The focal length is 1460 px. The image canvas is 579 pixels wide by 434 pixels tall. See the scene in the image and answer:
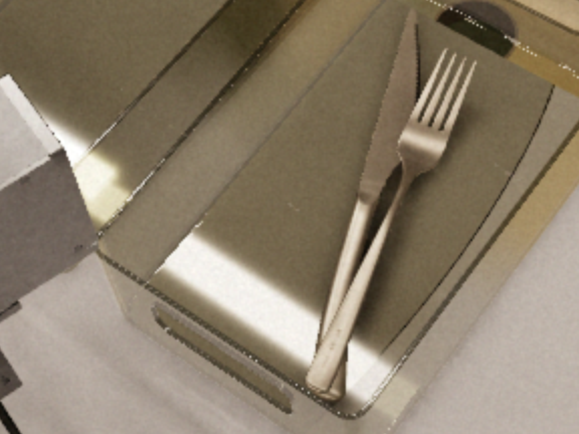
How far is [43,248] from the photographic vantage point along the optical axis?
58.0 cm

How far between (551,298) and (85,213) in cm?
26.3

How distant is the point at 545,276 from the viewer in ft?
2.42

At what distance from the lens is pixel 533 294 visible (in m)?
0.73

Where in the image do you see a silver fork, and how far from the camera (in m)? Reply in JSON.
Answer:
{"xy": [413, 141], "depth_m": 0.774}

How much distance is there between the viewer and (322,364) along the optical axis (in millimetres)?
710

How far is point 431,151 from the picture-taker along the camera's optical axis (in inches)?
30.42

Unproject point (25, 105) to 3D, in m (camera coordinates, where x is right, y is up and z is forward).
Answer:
(-0.100, 0.042, 0.546)

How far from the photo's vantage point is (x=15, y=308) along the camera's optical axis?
609 mm

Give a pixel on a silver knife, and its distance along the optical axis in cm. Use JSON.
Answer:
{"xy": [350, 258], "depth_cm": 74.0}

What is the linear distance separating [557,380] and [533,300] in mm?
44

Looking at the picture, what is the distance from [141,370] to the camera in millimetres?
730

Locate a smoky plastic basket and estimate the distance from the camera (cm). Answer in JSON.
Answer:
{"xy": [181, 258], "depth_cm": 75.5}

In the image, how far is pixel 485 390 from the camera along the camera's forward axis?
71.1 centimetres

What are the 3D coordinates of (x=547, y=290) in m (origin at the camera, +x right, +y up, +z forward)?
(0.128, -0.036, 0.734)
